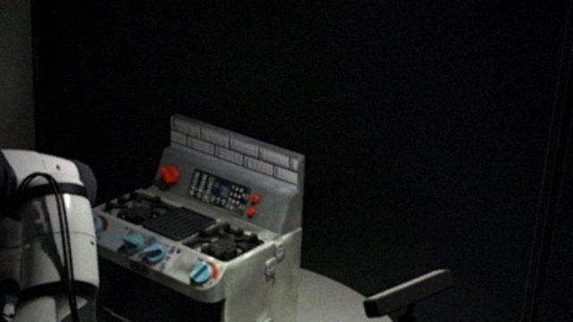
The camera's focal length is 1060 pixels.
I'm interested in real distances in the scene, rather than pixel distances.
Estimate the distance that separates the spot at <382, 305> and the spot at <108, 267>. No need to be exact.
About 0.8 m.
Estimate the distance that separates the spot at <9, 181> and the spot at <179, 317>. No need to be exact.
About 0.7 m.
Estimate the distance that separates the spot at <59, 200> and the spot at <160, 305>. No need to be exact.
About 0.8 m.
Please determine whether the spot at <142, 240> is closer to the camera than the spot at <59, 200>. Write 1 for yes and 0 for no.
0
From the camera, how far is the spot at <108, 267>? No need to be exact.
About 2.3 m.
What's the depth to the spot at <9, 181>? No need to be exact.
About 1.6 m.
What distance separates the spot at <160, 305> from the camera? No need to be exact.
About 2.3 m.
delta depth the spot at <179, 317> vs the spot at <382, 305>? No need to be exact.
About 0.6 m.
